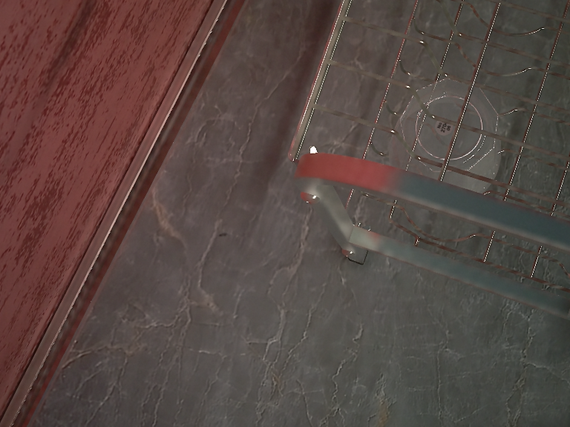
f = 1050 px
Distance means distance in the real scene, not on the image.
> Distance from the spot at (x=320, y=236) to the spot at (x=186, y=92)? Reply in plain English.
The spot at (x=186, y=92) and the spot at (x=320, y=236) are 0.179 meters apart.
> What's the camera's distance to the spot at (x=219, y=21)? Reply in plain English.
The spot at (x=219, y=21) has a depth from the camera of 0.913 meters.
> The spot at (x=358, y=23) and the spot at (x=320, y=236): which of them is farther from the lens? Reply in plain English.
For the spot at (x=358, y=23) versus the spot at (x=320, y=236), the deeper object is the spot at (x=320, y=236).
> Guess how far the spot at (x=410, y=353) is from the lens. Reply in plain English.
The depth of the spot at (x=410, y=353) is 0.822 meters.
> How much distance separates the camera from the spot at (x=186, y=92)? Reply in plain English.
The scene depth at the spot at (x=186, y=92) is 0.908 meters.
> Estimate the real-world distance between the spot at (x=410, y=353) and the spot at (x=358, y=23). Reply in plain English.
In the real scene, the spot at (x=410, y=353) and the spot at (x=358, y=23) are separated by 0.364 meters, point to point.
> Need depth of the spot at (x=264, y=64) from the camera. Reply in plain English.
In this image, the depth of the spot at (x=264, y=64) is roughly 0.875 meters.
